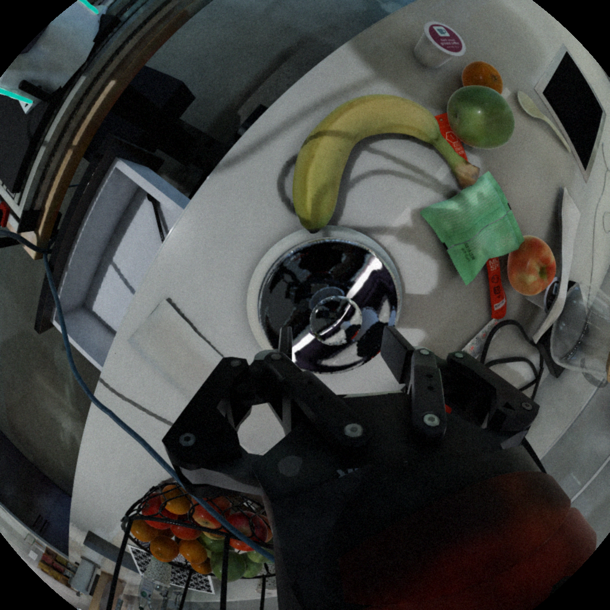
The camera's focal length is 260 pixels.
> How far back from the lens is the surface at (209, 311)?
25.7 centimetres.
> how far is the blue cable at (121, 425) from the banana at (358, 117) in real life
41.9 centimetres.
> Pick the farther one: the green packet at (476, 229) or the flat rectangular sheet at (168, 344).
The flat rectangular sheet.
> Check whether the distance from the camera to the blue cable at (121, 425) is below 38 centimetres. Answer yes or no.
Yes.
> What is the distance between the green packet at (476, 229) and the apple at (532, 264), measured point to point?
8.1 centimetres.
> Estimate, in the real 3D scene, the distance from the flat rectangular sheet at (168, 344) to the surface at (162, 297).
5.3 centimetres.
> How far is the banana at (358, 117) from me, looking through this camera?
17.9 centimetres.
